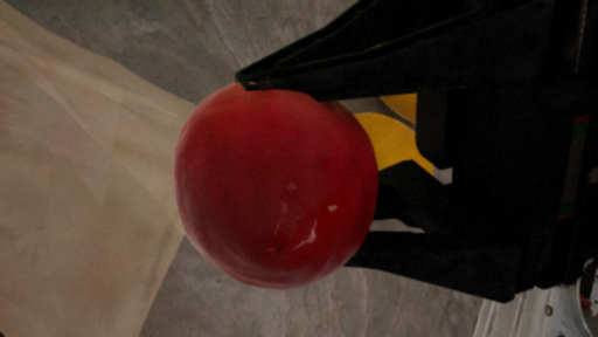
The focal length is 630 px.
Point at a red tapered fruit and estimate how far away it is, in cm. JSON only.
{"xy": [275, 177], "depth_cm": 13.9}
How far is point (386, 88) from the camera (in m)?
0.166
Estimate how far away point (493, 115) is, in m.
0.200
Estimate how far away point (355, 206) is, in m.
0.151
